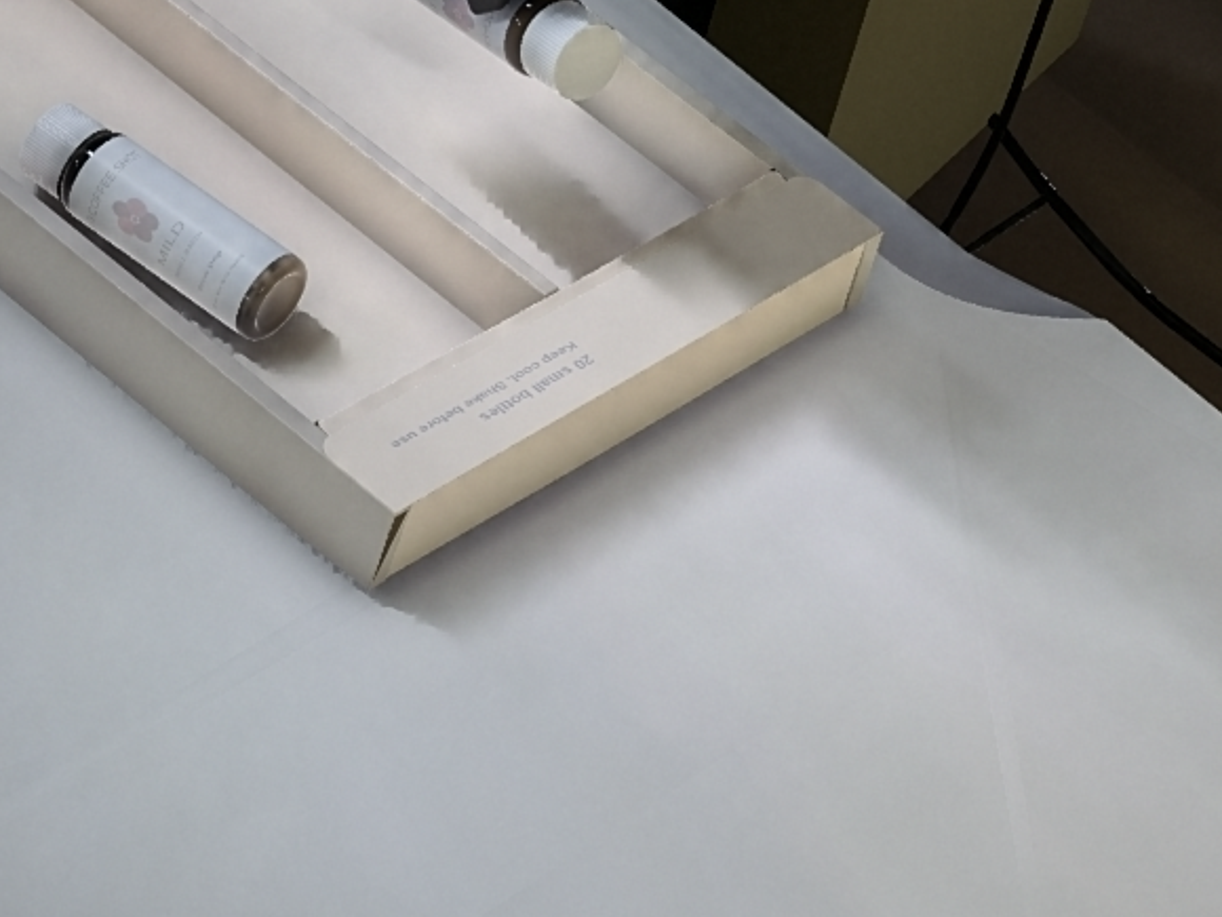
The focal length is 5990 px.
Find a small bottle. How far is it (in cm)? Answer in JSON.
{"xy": [140, 184], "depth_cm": 147.4}
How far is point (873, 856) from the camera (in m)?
1.398
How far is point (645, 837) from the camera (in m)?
1.385
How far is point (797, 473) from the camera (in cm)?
149.1
